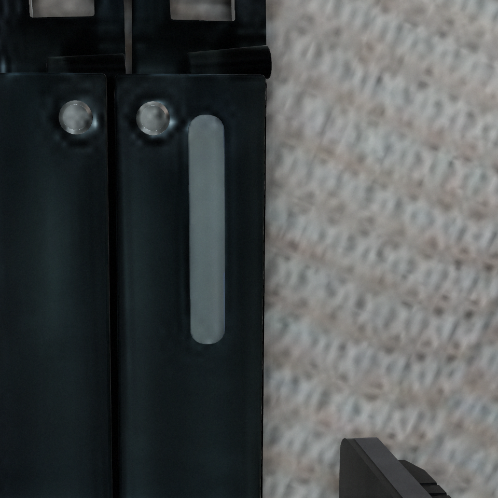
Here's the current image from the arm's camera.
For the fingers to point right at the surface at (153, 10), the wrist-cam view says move up.
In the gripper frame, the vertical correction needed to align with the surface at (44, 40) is 9 centimeters up.
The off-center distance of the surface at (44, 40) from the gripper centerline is 2 centimeters left.
